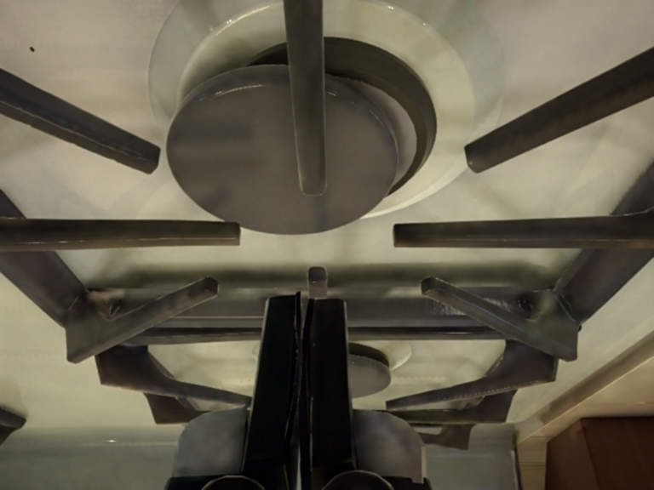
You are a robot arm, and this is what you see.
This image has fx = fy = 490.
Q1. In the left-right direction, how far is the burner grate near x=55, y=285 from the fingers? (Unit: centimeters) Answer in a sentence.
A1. Seen from the wrist camera, the burner grate near x=55, y=285 is offset from the fingertips by 11.4 centimetres left.

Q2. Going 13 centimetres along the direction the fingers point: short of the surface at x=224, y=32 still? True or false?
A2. False

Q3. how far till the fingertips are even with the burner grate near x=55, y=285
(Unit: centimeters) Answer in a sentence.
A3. Measured along the approach axis, the fingertips are short of the burner grate near x=55, y=285 by 8.1 centimetres.

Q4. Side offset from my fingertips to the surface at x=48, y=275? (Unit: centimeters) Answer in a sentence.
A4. The arm's lateral step to align the jaws with the surface at x=48, y=275 is 11.3 centimetres left.

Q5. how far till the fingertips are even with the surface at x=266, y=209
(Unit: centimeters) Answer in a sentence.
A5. Measured along the approach axis, the fingertips are short of the surface at x=266, y=209 by 6.6 centimetres.

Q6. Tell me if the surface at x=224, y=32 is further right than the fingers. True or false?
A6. False

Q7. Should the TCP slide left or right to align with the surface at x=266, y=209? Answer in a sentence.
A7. With the gripper as reference, the surface at x=266, y=209 sits to the left.

